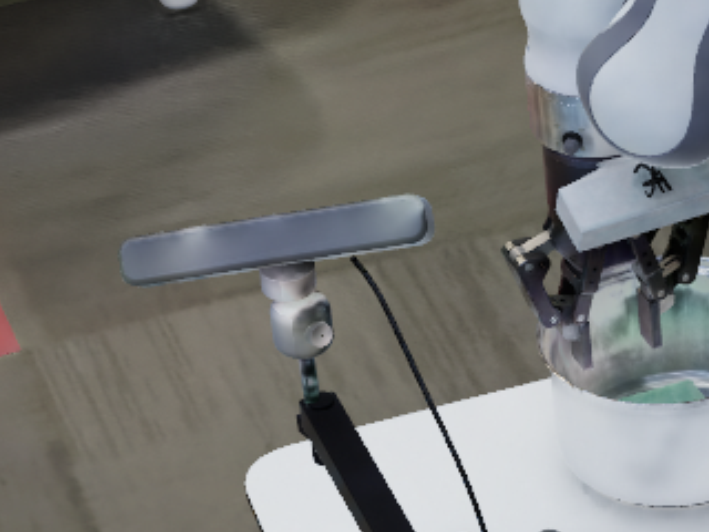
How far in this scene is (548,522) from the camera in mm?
3676

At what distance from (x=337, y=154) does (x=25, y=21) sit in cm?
42.8

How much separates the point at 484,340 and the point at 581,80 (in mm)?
1622

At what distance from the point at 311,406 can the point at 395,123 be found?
89.04 inches

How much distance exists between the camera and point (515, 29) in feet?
17.649

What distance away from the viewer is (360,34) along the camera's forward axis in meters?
5.401

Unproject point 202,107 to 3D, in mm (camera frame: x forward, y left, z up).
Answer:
(5318, 147, 153)

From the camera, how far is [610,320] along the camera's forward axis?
12.316 ft

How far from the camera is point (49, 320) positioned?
5.041 metres

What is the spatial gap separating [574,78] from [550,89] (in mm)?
20

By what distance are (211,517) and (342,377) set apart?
0.225 metres

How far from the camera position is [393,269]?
505.5 centimetres

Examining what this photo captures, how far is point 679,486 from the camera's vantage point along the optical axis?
3.646 metres

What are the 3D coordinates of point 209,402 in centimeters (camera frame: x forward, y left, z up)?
(490.8, 12.9, -12.2)

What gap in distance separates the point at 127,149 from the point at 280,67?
0.192 meters

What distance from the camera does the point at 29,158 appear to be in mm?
5273

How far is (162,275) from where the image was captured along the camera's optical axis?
2972 mm

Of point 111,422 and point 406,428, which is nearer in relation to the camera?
point 406,428

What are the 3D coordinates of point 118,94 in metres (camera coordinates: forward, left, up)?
(5.353, 0.229, 0.167)
